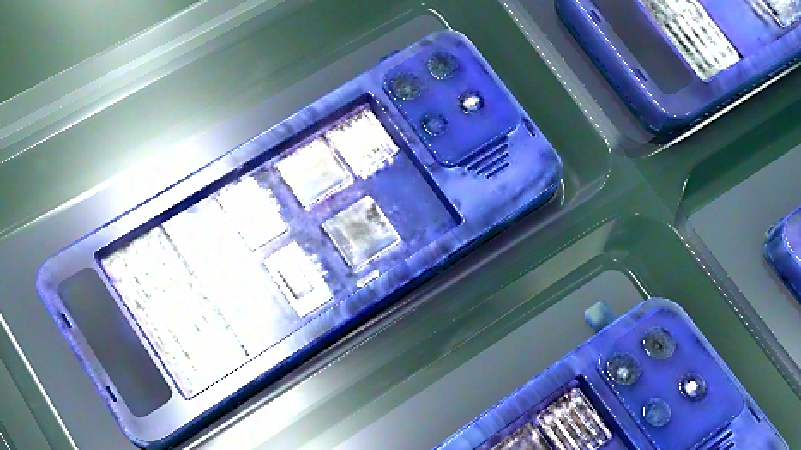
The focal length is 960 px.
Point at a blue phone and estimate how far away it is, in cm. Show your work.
Location: (177, 282)
Edges: (84, 370), (509, 92)
Size in the image = sqrt((509 - 84)**2 + (370 - 92)**2) = 508 px
Real size ~ 12.6 cm
Distance from the camera = focal length * real size / size in the image = 960 * 12.6 / 508 = 23.8 cm
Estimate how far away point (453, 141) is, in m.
0.248
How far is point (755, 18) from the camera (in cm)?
27.4
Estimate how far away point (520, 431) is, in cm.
23.4
